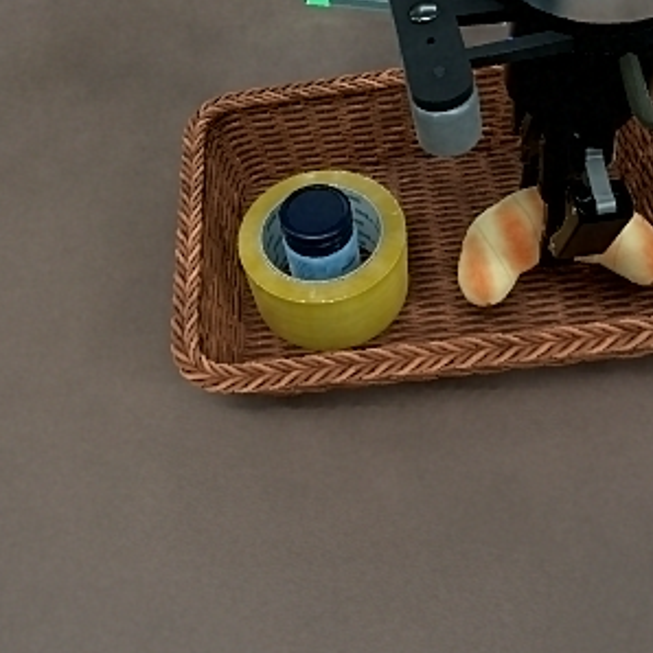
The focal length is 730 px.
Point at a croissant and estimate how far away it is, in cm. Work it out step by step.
Position in the image: (505, 226)
Endpoints: (476, 219), (529, 269)
Span in pixels = sqrt((529 - 476)^2 + (269 - 219)^2) = 73 px
Physical span: about 4.5 cm
Depth = focal length * physical span / span in pixels = 730 * 4.5 / 73 = 45.0 cm
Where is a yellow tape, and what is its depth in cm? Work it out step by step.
Position in the image: (285, 312)
Endpoints: (323, 170), (323, 350)
Span in pixels = 350 - 170 = 180 px
Physical span: about 12.0 cm
Depth = focal length * physical span / span in pixels = 730 * 12.0 / 180 = 48.7 cm
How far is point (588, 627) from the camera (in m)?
0.38
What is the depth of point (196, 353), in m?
0.42
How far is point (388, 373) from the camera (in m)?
0.40
